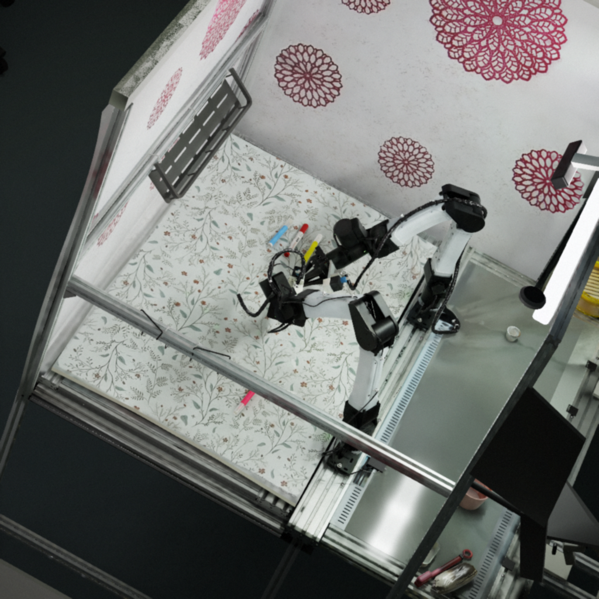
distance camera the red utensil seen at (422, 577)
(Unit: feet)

15.2

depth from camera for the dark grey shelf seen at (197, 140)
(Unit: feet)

16.2

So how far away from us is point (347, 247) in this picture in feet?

16.6

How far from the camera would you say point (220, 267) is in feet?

16.9

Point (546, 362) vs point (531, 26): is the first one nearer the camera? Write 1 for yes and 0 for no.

1

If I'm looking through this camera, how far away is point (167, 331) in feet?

14.5

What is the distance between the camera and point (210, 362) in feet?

14.5

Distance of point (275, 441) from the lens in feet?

15.8

